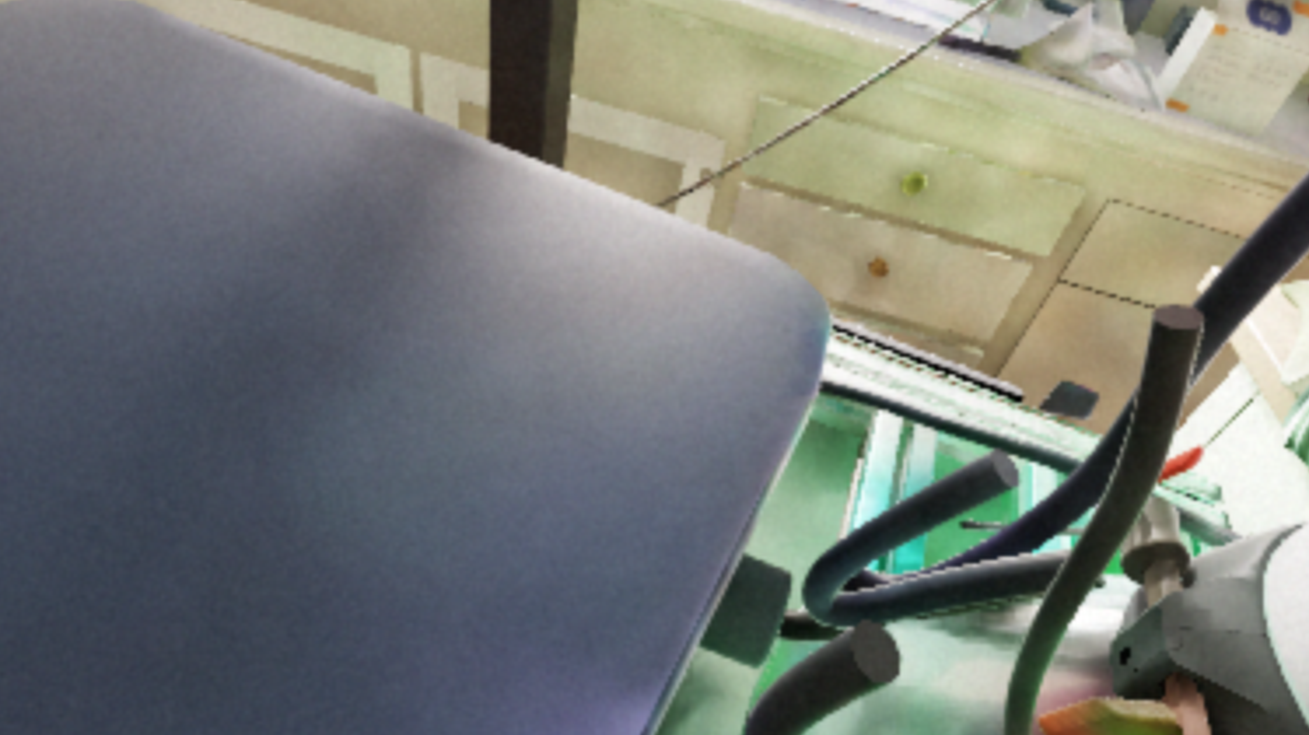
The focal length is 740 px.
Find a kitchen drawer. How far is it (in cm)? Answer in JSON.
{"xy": [988, 281], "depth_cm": 113.2}
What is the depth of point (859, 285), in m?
1.16
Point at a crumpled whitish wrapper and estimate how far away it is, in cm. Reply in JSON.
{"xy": [1065, 61], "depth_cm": 98.7}
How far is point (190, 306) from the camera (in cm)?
20.1
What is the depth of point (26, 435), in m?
0.16
